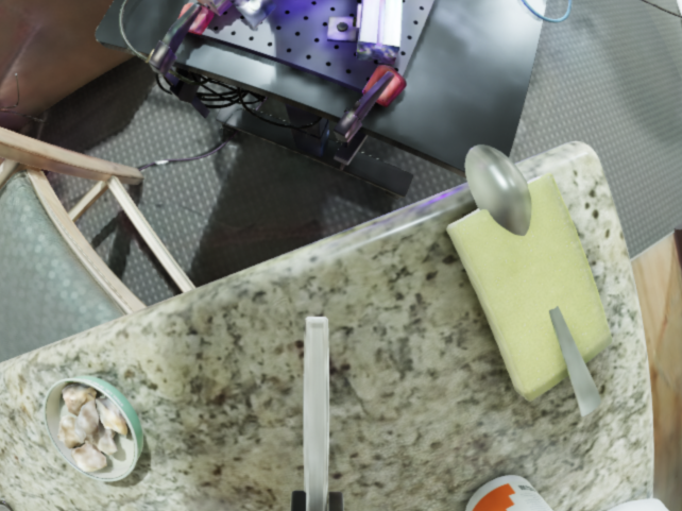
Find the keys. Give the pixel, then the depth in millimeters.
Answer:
[2, 510], 205 millimeters

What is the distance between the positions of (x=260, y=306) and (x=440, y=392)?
11.6 centimetres

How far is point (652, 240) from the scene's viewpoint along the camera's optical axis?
122.2 cm

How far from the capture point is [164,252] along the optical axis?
0.93 meters

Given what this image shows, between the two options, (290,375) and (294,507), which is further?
(290,375)

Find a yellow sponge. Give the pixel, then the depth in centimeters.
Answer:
(540,266), 19.8 centimeters

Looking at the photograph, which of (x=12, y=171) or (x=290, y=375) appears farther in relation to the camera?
(x=12, y=171)

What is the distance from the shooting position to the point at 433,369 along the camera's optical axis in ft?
0.71

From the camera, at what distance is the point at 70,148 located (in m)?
1.14

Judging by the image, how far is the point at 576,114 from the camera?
1195 mm

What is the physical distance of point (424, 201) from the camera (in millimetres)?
224

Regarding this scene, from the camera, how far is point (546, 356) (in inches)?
7.86

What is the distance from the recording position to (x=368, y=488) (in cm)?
21.9

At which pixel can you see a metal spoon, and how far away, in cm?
[506, 184], 19.0 cm

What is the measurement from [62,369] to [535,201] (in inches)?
12.27

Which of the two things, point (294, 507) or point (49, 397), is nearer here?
point (294, 507)

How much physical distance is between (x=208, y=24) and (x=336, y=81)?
0.18m

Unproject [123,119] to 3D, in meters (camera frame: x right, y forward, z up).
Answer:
(-0.740, 1.142, 0.459)

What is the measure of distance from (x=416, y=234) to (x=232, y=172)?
1049 mm

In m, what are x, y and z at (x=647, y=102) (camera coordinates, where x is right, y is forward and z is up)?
(1.291, 1.205, 0.608)
